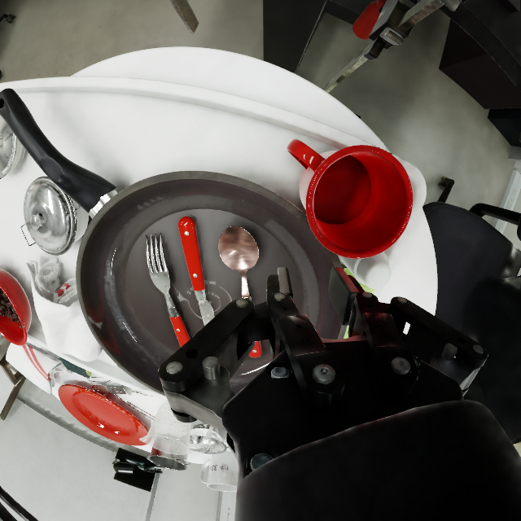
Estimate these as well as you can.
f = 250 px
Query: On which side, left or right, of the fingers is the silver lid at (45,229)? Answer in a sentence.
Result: Relative to the end effector, the silver lid at (45,229) falls on the left.
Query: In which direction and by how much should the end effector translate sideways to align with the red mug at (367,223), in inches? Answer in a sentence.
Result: The left-right offset of the red mug at (367,223) with respect to the end effector is 2.9 inches right.
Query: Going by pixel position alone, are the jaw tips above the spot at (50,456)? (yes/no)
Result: Yes.
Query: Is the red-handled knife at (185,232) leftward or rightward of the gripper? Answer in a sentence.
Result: Aligning the TCP with the red-handled knife at (185,232) requires a shift to the left.
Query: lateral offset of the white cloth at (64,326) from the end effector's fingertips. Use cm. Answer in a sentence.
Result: Relative to the jaws, the side-to-side position of the white cloth at (64,326) is 32.6 centimetres left.
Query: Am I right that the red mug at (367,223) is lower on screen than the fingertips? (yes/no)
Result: No.
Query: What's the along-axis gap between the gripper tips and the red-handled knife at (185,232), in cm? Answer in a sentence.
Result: The forward distance from the fingertips along the gripper's axis to the red-handled knife at (185,232) is 9.7 centimetres.
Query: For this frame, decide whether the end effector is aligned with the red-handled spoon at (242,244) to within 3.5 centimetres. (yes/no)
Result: no
